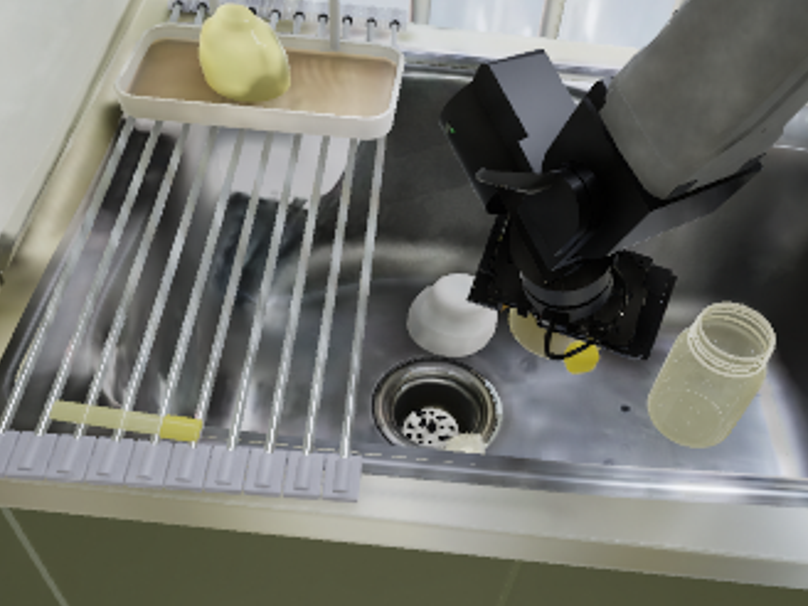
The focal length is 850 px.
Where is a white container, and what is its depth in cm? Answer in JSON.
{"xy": [466, 321], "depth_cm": 73.8}
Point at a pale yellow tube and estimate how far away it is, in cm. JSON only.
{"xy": [183, 424], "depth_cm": 44.2}
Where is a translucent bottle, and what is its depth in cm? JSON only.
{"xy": [723, 360], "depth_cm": 63.9}
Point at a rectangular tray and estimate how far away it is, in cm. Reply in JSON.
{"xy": [343, 102], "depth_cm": 61.6}
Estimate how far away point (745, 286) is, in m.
0.759
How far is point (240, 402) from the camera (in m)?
0.463
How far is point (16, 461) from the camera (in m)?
0.432
